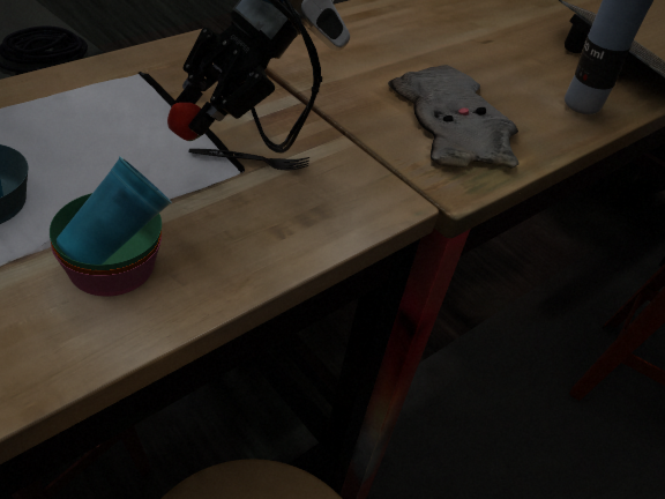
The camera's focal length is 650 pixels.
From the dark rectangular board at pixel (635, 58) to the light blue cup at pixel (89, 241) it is 1029mm.
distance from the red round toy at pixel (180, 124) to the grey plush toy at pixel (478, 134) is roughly 488mm
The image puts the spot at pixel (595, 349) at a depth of 2064mm.
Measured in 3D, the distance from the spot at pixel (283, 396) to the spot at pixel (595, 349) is 1117mm.
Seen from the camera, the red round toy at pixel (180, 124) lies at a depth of 747mm.
